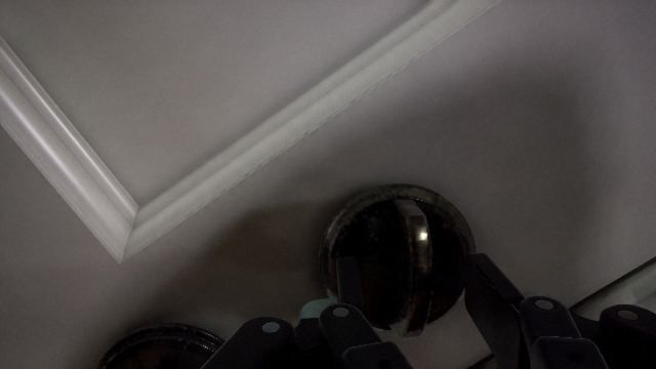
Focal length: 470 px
Is the gap between the camera and the spot at [211, 224] smaller than 3.4 in? True or false?

false

I want to know how far the spot at [435, 205] is from the camera. No need to be exact.

7 in

what is distance of the spot at [638, 260] to the camera
No need to be exact.

7 in

2 in: is the spot at [557, 339] farther than that from the camera? True or false?

true

Checking: how far is the spot at [312, 322] from my camera right now? No need to be exact.

5 in

Depth estimate for the spot at [417, 152], please. No need to be exact.

7 in

What's the depth of the spot at [521, 344] in this frame? No need to be exact.

5 in

I need the actual distance from the spot at [417, 152] to the spot at [521, 344], not the on-screen one. No need to be exact.

3 in

